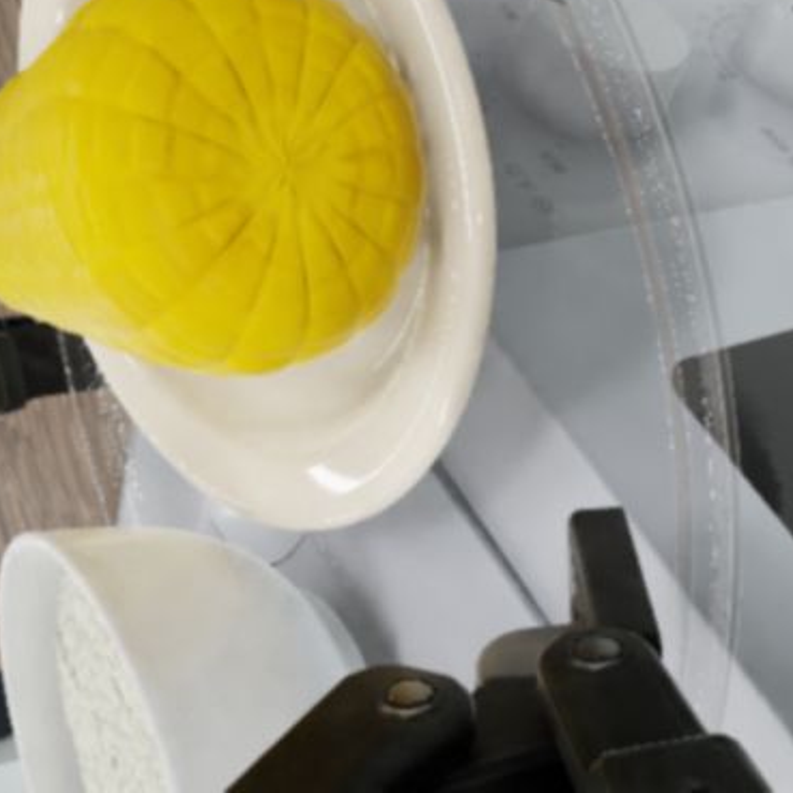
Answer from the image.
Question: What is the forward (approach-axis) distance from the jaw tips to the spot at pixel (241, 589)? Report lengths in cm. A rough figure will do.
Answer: 6

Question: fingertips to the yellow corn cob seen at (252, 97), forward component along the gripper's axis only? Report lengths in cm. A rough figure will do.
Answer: 1

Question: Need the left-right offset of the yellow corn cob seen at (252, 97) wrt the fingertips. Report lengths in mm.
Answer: 61 left

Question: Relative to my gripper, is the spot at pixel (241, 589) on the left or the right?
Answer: left

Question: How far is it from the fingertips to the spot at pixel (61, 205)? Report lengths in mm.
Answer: 98

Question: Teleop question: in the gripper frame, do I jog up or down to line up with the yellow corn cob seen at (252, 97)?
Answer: up

